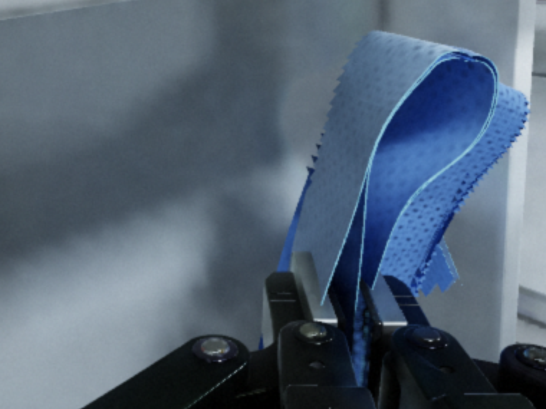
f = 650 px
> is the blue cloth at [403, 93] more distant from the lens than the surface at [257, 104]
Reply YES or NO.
NO
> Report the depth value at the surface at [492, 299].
approximately 319 millimeters
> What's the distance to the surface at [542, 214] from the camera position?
approximately 430 millimeters
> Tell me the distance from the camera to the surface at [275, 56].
approximately 270 millimeters
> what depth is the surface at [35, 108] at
approximately 205 millimeters
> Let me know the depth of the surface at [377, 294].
approximately 139 millimeters
